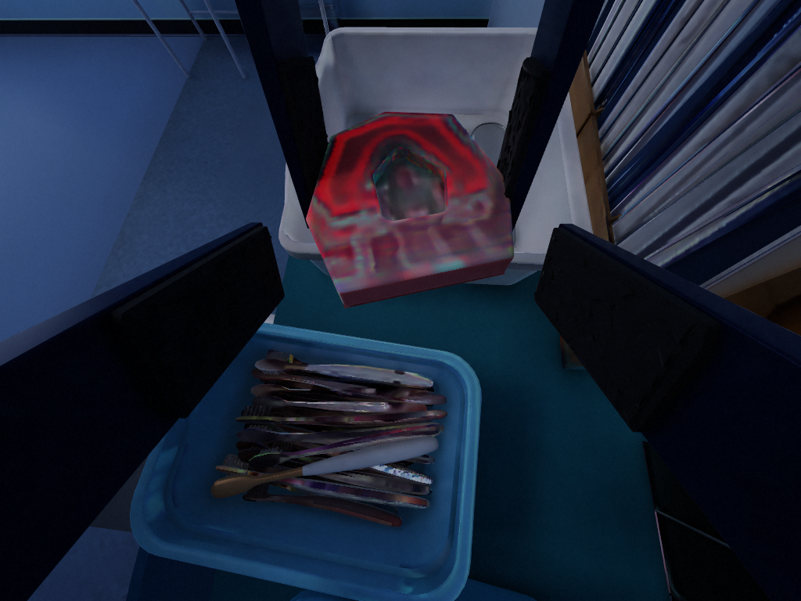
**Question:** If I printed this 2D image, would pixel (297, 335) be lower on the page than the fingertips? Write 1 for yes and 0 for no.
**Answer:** 1

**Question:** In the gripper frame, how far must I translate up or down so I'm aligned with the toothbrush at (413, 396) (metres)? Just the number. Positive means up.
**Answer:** -0.165

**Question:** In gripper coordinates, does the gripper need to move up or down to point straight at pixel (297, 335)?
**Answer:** down

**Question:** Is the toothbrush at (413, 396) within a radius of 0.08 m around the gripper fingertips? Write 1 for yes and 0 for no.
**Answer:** 0

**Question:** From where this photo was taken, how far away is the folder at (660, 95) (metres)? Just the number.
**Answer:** 0.222

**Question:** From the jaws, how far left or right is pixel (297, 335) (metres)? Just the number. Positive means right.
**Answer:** -0.087

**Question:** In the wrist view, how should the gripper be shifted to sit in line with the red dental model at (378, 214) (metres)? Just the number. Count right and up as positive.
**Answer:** [-0.010, +0.014]

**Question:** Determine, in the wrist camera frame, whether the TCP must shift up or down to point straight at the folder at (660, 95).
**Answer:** up

